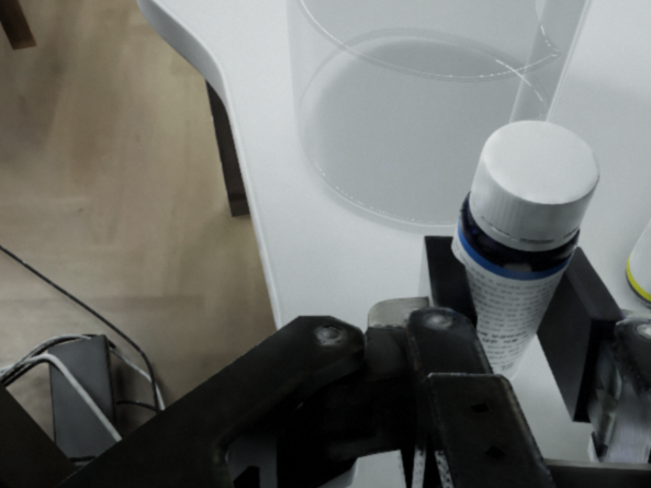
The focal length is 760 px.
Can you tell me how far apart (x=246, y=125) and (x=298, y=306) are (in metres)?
0.079

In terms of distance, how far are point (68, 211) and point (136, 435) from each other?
115.7 cm

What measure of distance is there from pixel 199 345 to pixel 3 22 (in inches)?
22.91

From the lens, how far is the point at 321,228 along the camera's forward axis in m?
0.253

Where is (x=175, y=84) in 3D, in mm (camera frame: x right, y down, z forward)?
(-266, -281, 1342)

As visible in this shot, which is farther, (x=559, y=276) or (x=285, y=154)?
(x=285, y=154)

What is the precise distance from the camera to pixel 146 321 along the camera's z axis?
3.534ft

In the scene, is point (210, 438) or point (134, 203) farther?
point (134, 203)

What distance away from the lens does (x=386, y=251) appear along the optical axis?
0.248 m

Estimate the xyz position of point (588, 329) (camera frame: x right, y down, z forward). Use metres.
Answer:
(0.047, 0.015, 0.135)

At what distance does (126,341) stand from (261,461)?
0.997 m

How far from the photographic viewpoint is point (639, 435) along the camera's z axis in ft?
0.355

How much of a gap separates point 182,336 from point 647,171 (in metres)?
0.871

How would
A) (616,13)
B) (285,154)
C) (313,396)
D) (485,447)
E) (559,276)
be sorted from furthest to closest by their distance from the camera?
(616,13), (285,154), (559,276), (313,396), (485,447)

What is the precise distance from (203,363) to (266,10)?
30.80 inches

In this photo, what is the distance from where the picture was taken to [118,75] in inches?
53.46

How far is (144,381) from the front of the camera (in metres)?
1.026

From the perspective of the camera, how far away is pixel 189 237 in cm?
115.8

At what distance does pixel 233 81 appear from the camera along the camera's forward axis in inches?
11.52

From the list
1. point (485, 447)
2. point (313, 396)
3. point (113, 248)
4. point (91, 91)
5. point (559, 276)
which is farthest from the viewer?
point (91, 91)

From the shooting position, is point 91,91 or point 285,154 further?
point 91,91

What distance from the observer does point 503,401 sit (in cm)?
9.9

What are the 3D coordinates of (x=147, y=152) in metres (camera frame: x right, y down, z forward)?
(-0.293, -0.150, 1.254)
